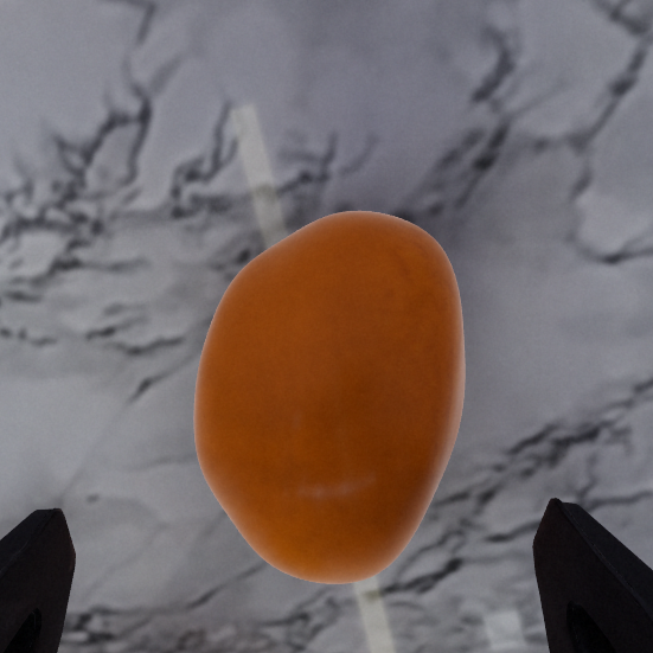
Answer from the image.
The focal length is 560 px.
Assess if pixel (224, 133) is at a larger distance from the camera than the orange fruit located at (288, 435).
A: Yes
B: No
A
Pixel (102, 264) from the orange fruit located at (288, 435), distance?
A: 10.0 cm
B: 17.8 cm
A
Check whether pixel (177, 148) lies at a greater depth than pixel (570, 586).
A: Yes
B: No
A
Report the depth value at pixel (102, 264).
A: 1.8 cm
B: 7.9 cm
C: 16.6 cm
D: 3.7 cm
C
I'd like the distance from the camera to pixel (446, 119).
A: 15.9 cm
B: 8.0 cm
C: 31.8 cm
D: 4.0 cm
A
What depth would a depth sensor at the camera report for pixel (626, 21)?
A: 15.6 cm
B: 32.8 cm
A
